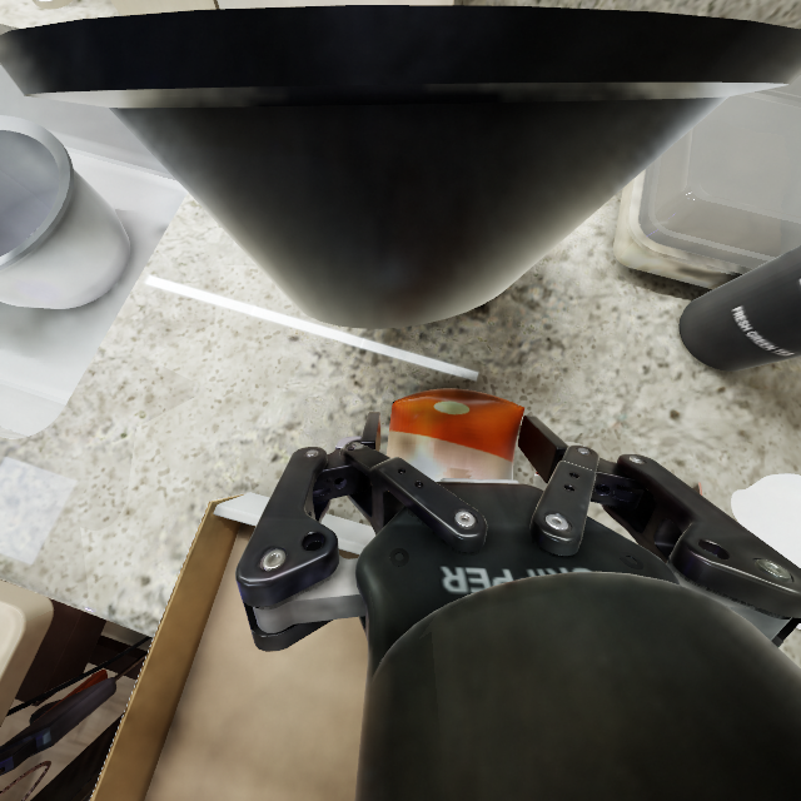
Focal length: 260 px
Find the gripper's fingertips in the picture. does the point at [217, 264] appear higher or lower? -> In the picture, the point at [217, 264] appears higher than the gripper's fingertips.
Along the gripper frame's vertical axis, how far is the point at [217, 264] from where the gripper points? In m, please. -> The TCP, moving up or down in the gripper's own frame to center on the point at [217, 264], needs to go 0.102 meters up.
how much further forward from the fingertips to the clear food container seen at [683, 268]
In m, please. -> Still 0.093 meters.
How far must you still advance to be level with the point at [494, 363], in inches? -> 2.5 inches ahead.
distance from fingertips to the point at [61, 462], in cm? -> Estimated at 29.9 centimeters.
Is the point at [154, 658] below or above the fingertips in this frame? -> The point at [154, 658] appears below the fingertips in the frame.
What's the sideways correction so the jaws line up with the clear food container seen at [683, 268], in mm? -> For the clear food container seen at [683, 268]: 209 millimeters right.
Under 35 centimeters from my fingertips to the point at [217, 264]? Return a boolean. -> True
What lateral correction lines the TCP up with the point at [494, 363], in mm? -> It comes to 49 millimeters right.
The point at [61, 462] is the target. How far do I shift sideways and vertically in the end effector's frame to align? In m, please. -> In the gripper frame, pointing the fingers straight at the point at [61, 462] calls for a shift of 0.295 meters left and 0.045 meters down.
